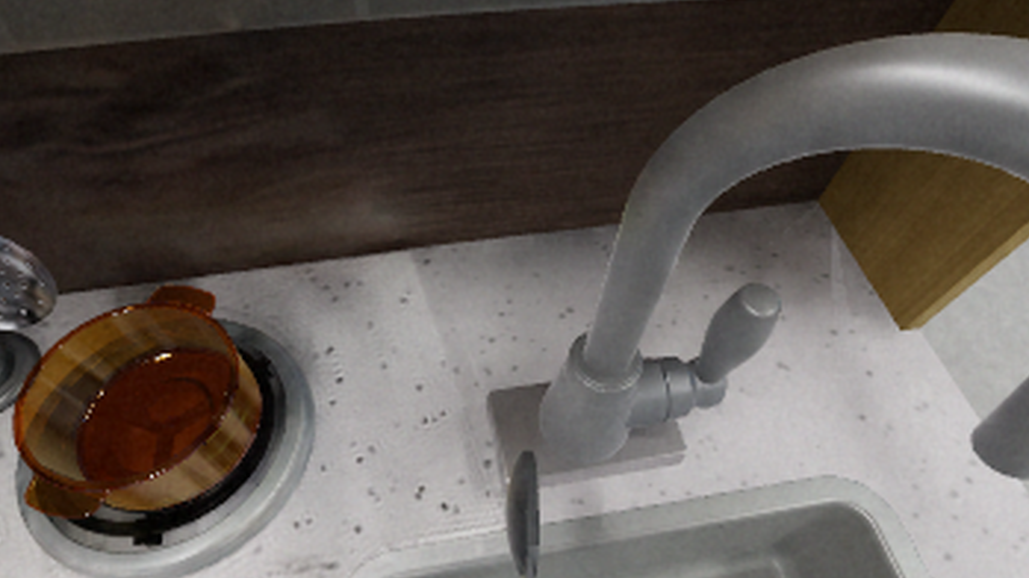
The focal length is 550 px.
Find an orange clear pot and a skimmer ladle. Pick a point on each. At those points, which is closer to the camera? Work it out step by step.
Orange clear pot: pixel (140, 423), depth ≈ 25.5 cm
Skimmer ladle: pixel (33, 272), depth ≈ 22.9 cm
Comparison: 22.9 < 25.5
Closer: skimmer ladle
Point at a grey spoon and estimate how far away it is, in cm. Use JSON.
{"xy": [520, 499], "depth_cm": 14.6}
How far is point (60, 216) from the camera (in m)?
0.272
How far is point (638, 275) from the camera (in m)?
0.159
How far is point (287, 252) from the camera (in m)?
0.321
